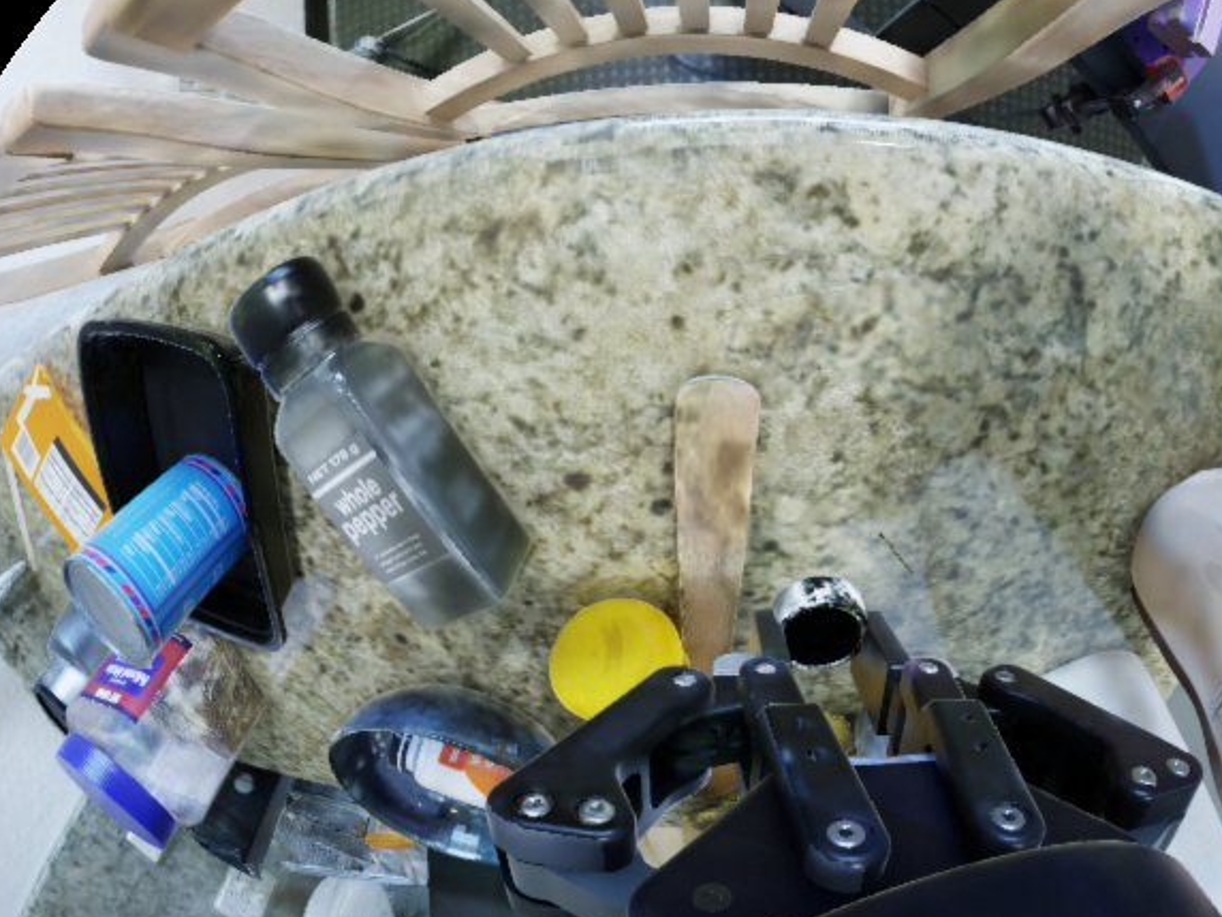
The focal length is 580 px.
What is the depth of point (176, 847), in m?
0.51
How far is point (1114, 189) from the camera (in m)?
0.17
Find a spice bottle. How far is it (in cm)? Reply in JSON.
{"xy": [413, 458], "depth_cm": 21.0}
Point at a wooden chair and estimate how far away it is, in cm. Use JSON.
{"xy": [975, 73], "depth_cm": 25.1}
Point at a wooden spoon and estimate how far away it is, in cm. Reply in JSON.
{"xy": [721, 415], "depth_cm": 23.4}
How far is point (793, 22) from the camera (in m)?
0.30
